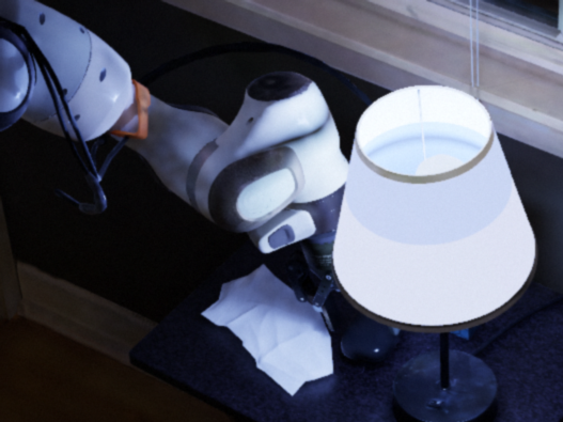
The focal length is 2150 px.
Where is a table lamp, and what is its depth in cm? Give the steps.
Pixel: (459, 268)
Opposite edges: (345, 298), (531, 228)
Apparent span = √((531 - 345)² + (298 - 228)²) = 199 px
Physical span ≈ 20.7 cm
Depth = focal length · physical span / apparent span = 2150 · 20.7 / 199 = 223.6 cm
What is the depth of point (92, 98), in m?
2.106
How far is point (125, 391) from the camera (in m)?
3.384
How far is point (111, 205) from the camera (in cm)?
320.8
